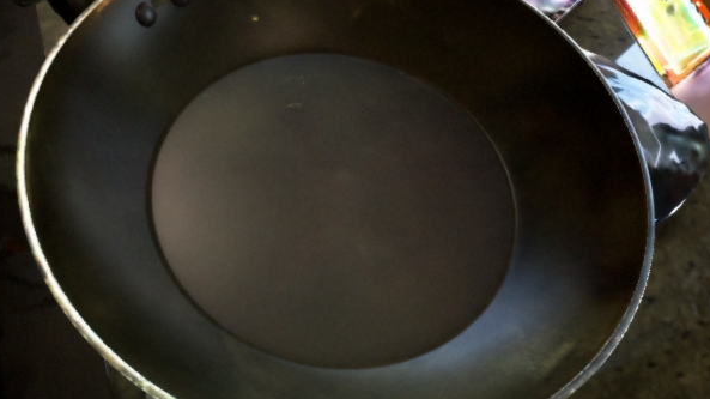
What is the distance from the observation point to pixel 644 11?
179.5 centimetres

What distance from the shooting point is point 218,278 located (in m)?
0.178

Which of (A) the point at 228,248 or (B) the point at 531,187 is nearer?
(A) the point at 228,248

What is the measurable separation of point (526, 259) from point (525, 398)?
65 millimetres

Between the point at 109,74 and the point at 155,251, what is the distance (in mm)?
66

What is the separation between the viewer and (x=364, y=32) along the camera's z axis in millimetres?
243

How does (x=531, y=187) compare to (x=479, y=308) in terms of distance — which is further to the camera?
(x=531, y=187)

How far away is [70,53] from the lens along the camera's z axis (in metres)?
0.174

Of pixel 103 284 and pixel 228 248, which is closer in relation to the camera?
pixel 103 284

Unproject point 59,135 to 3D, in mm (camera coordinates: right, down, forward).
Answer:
(-94, -20, 166)

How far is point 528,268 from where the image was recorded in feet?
0.642

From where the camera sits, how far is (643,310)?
17.47 inches

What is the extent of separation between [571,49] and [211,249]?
157mm

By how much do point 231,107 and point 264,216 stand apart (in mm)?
52

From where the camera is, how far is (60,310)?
1.096ft

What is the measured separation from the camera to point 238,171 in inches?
7.94

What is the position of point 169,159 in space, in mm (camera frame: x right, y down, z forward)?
(-70, -15, 199)
